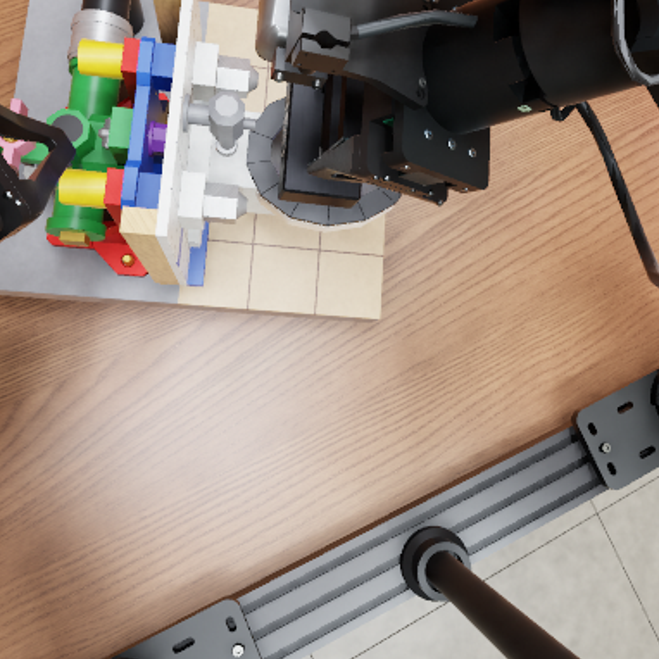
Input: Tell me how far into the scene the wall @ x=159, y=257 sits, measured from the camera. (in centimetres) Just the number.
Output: 43.0
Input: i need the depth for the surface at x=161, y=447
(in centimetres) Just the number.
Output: 56.3
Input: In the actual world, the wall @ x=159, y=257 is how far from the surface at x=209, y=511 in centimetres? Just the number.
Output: 22.9
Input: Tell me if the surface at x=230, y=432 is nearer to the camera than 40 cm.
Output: No
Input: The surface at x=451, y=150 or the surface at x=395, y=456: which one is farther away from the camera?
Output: surface at x=395, y=456
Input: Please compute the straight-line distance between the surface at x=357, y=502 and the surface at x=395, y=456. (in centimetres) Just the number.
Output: 4.8
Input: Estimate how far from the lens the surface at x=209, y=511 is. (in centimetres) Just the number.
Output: 56.5
